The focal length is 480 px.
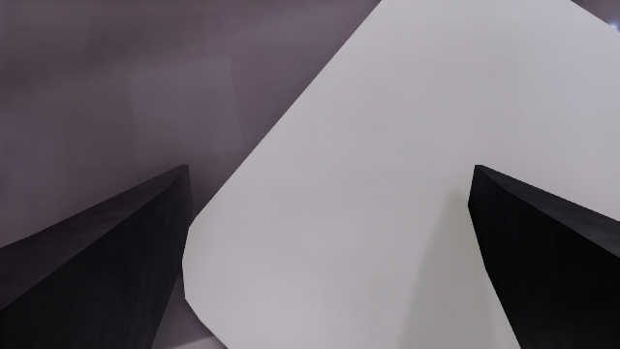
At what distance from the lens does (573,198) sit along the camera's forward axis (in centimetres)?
10.3

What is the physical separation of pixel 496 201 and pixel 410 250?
23 mm

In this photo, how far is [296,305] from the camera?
0.10 metres

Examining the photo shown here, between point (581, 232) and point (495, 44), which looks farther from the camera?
point (495, 44)

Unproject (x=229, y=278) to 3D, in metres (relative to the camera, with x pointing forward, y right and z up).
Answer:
(0.103, -0.018, -0.023)

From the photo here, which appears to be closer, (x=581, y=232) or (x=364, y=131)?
(x=581, y=232)

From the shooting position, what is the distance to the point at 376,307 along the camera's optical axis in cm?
10.0

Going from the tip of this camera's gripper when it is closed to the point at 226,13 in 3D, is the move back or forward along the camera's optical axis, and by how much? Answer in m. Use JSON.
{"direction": "forward", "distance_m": 0.020}

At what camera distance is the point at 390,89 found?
112 mm

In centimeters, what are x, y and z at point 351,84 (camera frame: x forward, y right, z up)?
(11.3, 1.0, 2.1)

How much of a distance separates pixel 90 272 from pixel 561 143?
0.10 metres

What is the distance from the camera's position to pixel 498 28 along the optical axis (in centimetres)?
11.4

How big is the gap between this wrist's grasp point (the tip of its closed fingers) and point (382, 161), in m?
0.01

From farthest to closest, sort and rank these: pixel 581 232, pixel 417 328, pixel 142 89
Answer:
pixel 142 89
pixel 417 328
pixel 581 232

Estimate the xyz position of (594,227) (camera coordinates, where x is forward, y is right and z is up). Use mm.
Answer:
(68, 41, -8)

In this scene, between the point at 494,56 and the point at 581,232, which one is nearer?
the point at 581,232

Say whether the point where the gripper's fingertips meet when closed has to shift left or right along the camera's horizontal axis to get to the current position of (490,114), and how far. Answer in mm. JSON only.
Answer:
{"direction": "right", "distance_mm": 37}

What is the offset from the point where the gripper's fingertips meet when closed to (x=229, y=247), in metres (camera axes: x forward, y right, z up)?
(0.003, -0.022, -0.012)

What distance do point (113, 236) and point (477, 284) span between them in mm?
72

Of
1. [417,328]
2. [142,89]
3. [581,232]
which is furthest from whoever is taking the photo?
[142,89]

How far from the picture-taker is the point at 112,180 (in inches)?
4.45

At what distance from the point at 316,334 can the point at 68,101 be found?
8.3 centimetres

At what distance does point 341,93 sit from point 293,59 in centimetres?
1.6

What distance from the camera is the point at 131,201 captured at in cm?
7.9

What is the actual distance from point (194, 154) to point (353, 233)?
42 mm

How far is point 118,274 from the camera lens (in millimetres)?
71

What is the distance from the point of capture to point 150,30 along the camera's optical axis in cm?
12.3
